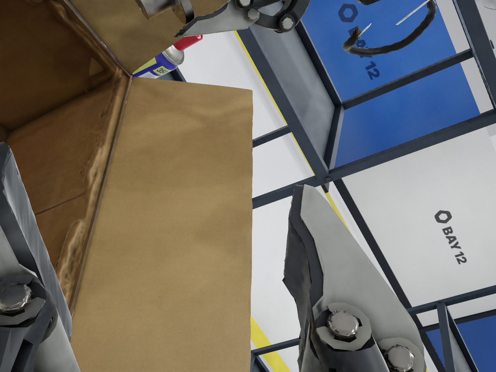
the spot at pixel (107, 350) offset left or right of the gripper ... Left: 6.9 cm.
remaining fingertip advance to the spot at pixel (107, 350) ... 7.6 cm.
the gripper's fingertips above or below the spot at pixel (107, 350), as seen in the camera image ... Above.
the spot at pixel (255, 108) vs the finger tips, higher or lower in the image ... Higher.
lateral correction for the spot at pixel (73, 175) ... Left: 12.4 cm.
